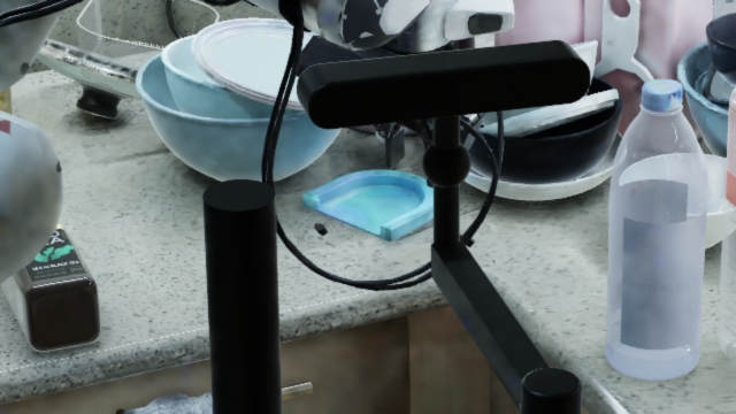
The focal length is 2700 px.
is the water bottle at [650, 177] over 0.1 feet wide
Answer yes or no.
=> yes
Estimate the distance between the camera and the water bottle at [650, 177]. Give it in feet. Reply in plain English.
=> The water bottle at [650, 177] sits about 7.1 feet away.
